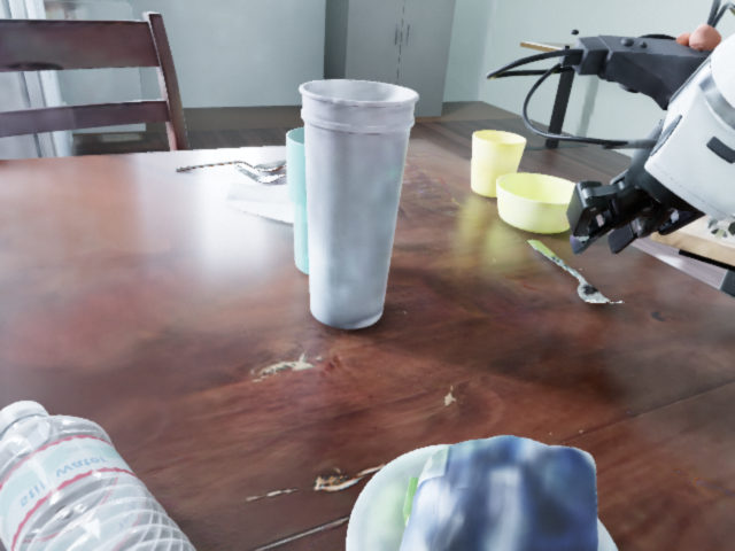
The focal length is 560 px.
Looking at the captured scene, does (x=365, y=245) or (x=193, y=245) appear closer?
(x=365, y=245)

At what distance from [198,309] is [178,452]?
0.175 meters

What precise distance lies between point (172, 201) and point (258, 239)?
164 mm

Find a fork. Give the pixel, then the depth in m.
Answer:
(585, 293), 0.580 m

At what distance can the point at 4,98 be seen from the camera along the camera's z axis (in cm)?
179.3

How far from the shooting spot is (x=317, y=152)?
422mm

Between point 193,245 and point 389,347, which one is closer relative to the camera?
point 389,347

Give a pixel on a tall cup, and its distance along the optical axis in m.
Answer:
[355, 254], 0.455 m

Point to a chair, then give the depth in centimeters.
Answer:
[49,48], 90.8 centimeters

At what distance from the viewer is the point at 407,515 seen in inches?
11.38

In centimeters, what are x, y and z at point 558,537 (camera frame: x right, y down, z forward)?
(8.6, 11.8, 25.1)

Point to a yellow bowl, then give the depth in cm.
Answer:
[551, 194], 78.6 cm

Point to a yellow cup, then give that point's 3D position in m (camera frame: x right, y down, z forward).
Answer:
(490, 164), at (0.177, -0.159, 0.799)

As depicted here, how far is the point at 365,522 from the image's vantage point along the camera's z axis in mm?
283

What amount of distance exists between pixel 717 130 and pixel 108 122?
37.01 inches

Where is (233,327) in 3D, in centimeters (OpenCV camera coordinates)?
(-11.7, 4.6, 48.6)

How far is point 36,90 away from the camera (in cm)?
181.8

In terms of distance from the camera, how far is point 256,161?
0.909 meters

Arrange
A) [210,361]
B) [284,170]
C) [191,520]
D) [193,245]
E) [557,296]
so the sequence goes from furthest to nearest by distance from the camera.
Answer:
[284,170]
[193,245]
[557,296]
[210,361]
[191,520]

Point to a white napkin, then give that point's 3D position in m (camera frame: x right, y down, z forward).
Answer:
[246, 202], at (-0.161, -0.097, 0.738)

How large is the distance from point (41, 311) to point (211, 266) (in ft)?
0.524

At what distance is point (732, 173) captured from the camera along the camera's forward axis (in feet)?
1.192

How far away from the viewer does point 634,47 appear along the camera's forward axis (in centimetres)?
44.1
